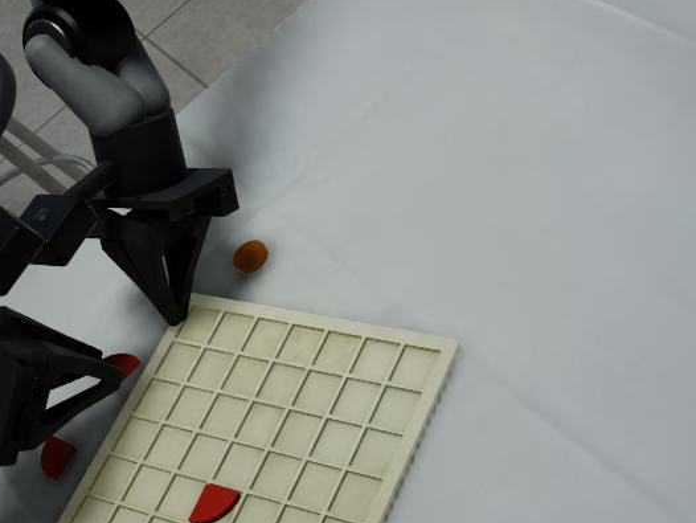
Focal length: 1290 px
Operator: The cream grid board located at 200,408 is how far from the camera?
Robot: 84 cm
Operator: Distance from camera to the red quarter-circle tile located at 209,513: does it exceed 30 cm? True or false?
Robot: true
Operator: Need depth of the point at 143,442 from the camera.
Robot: 85 cm
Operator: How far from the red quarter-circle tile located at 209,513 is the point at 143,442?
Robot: 9 cm
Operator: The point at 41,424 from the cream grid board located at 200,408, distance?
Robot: 10 cm
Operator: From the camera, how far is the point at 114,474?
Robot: 84 cm
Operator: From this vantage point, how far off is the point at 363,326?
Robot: 82 cm
